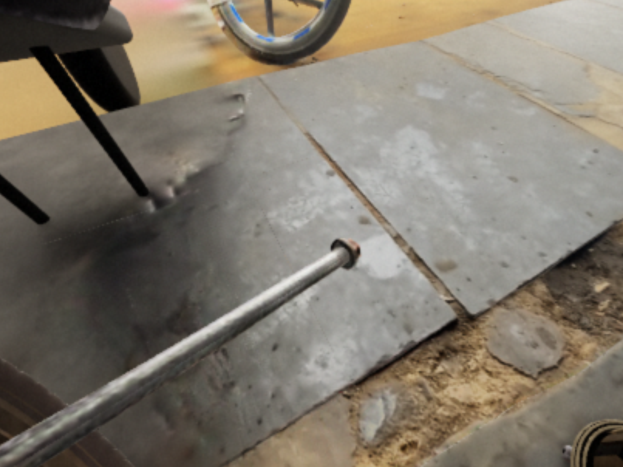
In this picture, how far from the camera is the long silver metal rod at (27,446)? 10.5 cm
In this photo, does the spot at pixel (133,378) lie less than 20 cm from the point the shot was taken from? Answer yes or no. yes
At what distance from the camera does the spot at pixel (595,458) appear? 29.9 cm
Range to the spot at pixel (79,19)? 18.2 cm
